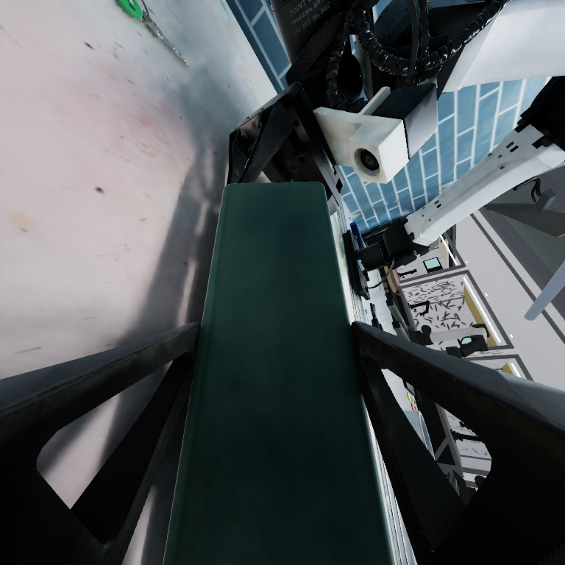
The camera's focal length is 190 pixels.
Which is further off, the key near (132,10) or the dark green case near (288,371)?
key
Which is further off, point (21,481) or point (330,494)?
point (330,494)
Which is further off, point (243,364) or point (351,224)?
point (351,224)
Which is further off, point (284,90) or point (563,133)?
point (563,133)
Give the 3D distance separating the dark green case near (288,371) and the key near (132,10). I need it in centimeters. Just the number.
26.6
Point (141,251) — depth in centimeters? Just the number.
10.1
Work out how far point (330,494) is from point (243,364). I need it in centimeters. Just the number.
5.2
